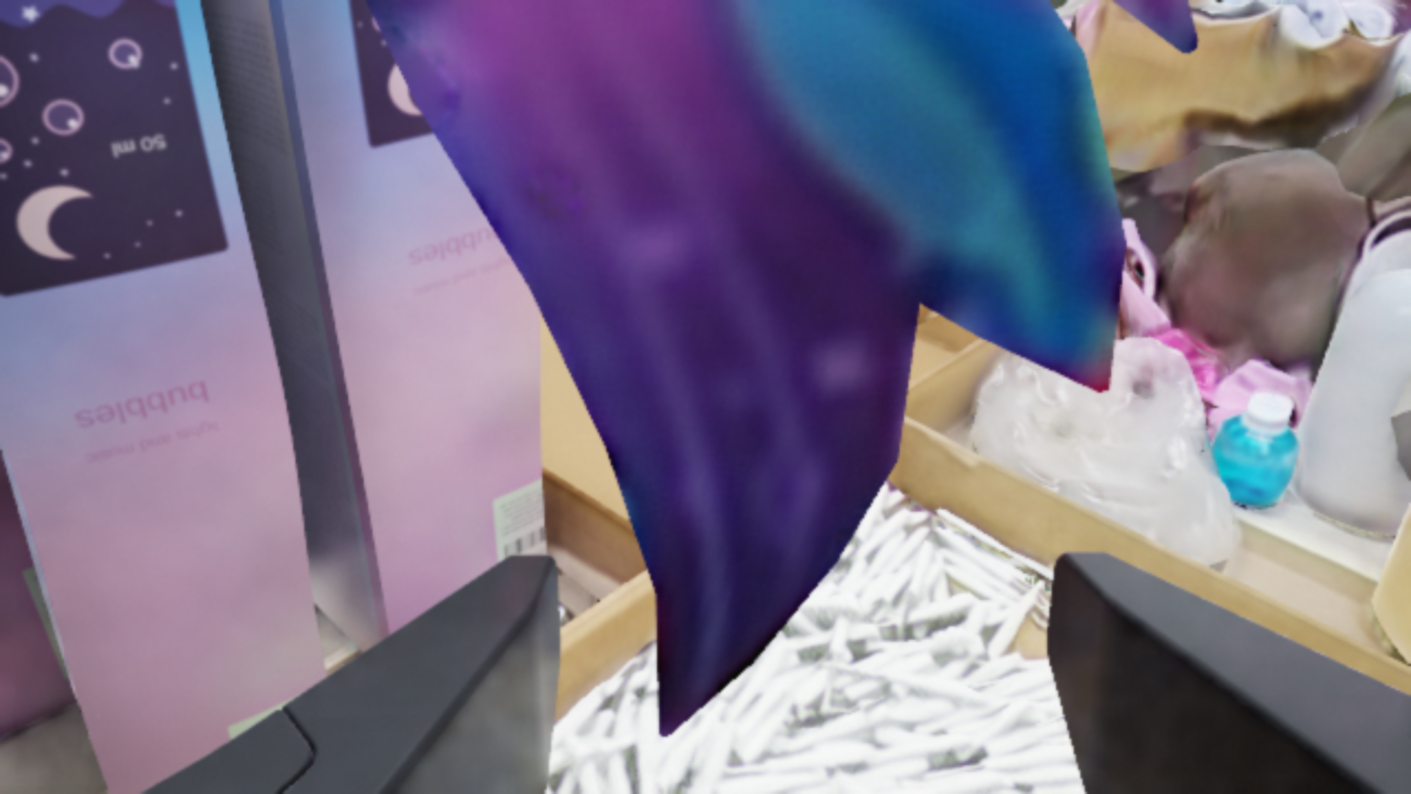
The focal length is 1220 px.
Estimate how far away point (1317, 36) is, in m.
0.670
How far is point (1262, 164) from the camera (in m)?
0.768
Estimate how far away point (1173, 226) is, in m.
0.893
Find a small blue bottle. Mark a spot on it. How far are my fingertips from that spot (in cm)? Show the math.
Where the fingertips would meet: pixel (804, 610), depth ≈ 11.0 cm
Small blue bottle: pixel (1251, 468), depth ≈ 74.4 cm
Forward = object depth - fingertip depth = 74.4 - 11.0 = 63.4 cm
Right of the fingertips ≈ 32.3 cm
Down from the fingertips ≈ 2.4 cm
Distance = √(forward² + right² + down²) = √(63.4² + 32.3² + 2.4²) = 71.2 cm
